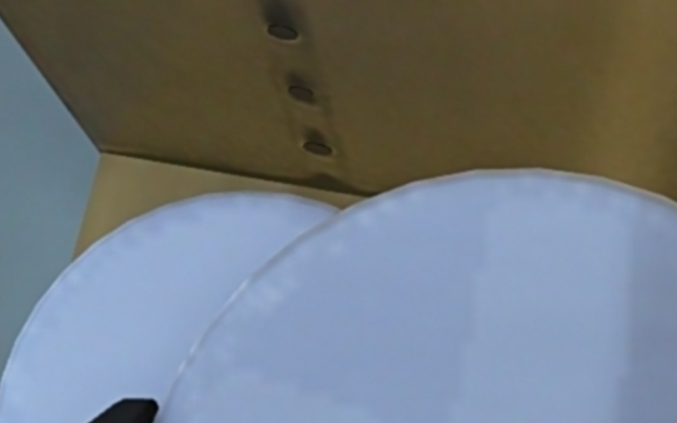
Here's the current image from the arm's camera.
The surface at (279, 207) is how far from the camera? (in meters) 0.177 meters
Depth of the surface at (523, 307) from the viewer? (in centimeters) 10.7 centimeters
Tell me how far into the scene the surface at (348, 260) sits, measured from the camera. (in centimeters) 11.0 centimeters
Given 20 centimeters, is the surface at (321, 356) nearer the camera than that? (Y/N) Y
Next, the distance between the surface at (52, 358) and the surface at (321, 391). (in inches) 2.9 inches
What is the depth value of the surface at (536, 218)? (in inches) 4.3 inches
